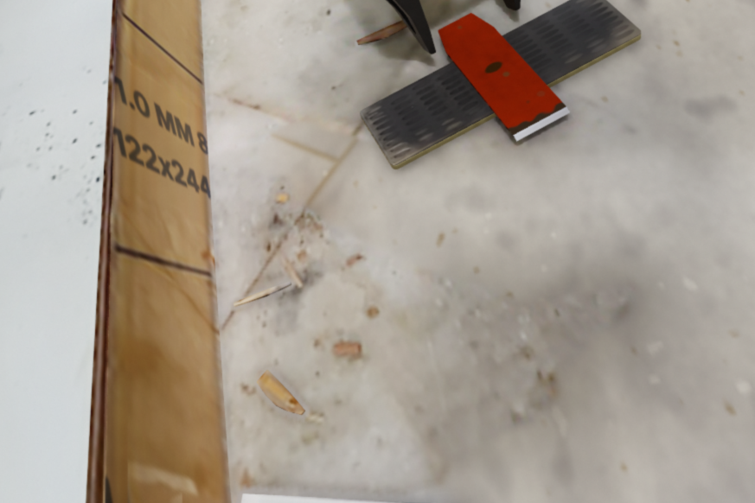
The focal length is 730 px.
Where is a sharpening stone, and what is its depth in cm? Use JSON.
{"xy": [425, 107], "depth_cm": 43.3}
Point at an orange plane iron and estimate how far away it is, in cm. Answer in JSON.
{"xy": [513, 76], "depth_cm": 42.7}
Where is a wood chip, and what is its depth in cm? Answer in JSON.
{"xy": [269, 383], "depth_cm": 36.1}
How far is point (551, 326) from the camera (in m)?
0.34
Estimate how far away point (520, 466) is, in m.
0.31
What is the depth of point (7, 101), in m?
0.38
